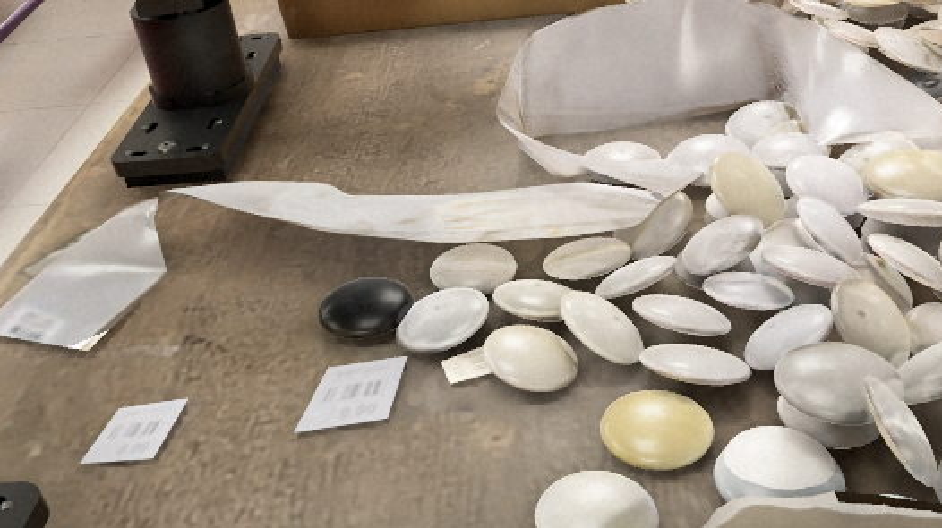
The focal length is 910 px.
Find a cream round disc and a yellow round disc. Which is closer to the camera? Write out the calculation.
Cream round disc: pixel (735, 169), depth ≈ 41.8 cm
Yellow round disc: pixel (676, 428), depth ≈ 33.7 cm
Depths: 33.7 < 41.8
Closer to the camera: yellow round disc
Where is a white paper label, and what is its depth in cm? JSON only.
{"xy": [366, 382], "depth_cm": 39.0}
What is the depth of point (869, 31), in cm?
58.5
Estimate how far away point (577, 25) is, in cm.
54.2
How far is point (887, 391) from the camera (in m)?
0.308
